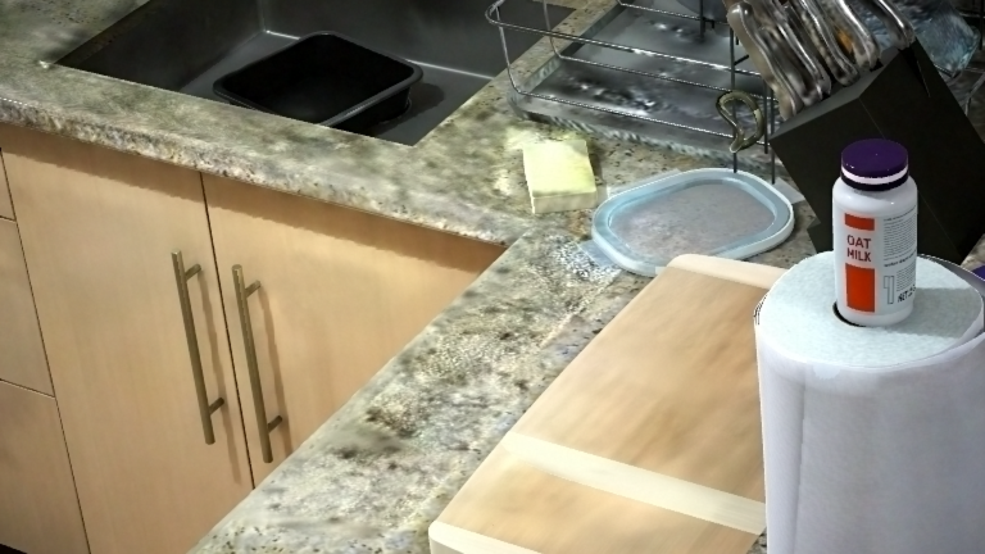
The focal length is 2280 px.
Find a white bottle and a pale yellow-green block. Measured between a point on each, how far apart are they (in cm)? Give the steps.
White bottle: at (885, 290), depth: about 133.5 cm
Pale yellow-green block: at (561, 171), depth: about 229.3 cm
Difference in the image plane: about 19.7 cm
Depth difference = 229.3 - 133.5 = 95.8 cm
Total distance = sqrt(difference in the image plane^2 + depth difference^2) = sqrt(19.7^2 + 95.8^2) = 97.8 cm
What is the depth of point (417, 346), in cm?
208.4
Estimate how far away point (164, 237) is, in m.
2.611
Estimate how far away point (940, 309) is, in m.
1.360
